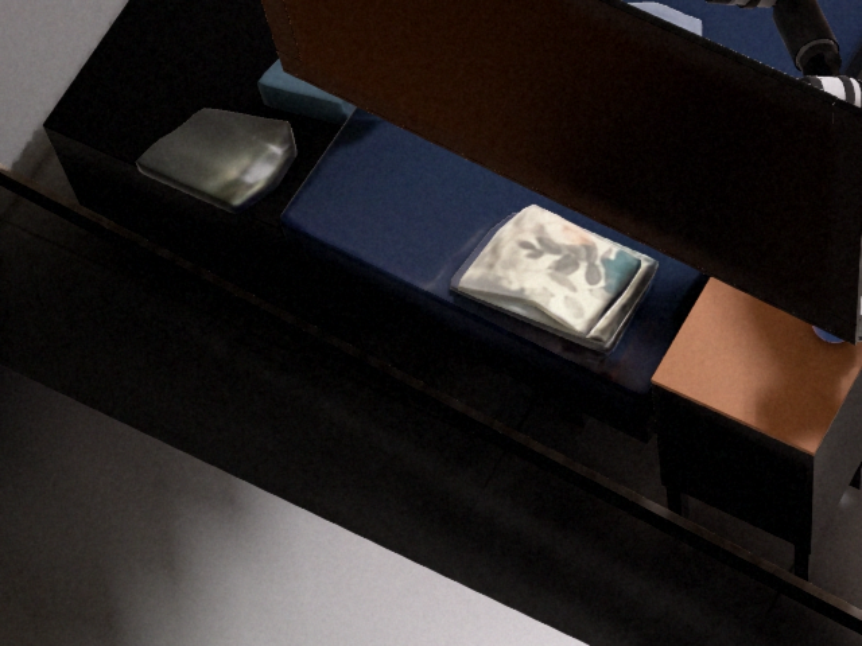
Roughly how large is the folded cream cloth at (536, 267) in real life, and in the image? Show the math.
Real size ≈ 24.2 cm
Endpoints: (490, 243), (611, 307)
Size in pixels = √((611 − 490)² + (307 − 243)²) = 137 px
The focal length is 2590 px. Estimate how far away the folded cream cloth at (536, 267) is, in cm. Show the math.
Distance = focal length × real size ÷ size in pixels = 2590 × 24.2 ÷ 137 = 457.5 cm
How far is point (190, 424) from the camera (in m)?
4.93
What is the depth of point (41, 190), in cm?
513.0
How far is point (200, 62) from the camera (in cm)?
488.1
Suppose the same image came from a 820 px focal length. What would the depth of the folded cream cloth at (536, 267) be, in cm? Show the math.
Distance = focal length × real size ÷ size in pixels = 820 × 24.2 ÷ 137 = 144.8 cm
